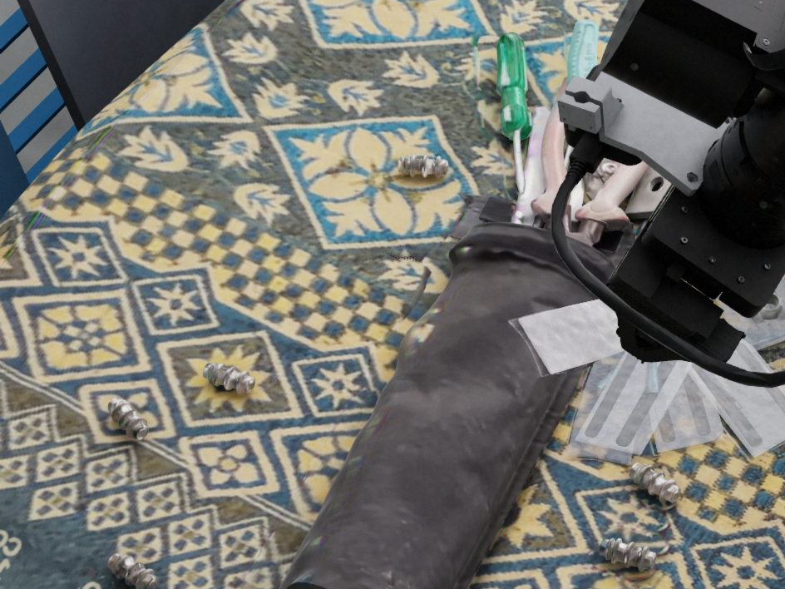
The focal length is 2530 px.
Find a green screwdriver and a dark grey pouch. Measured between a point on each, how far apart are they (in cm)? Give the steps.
Green screwdriver: at (514, 81), depth ≈ 178.8 cm
Dark grey pouch: at (411, 561), depth ≈ 148.1 cm
Gap across the image ≈ 29.3 cm
Depth gap = 178.8 − 148.1 = 30.7 cm
Total distance = √(gap across the image² + depth gap²) = √(29.3² + 30.7²) = 42.4 cm
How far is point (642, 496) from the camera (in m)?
1.55
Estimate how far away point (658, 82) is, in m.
1.11
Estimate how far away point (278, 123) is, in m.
1.81
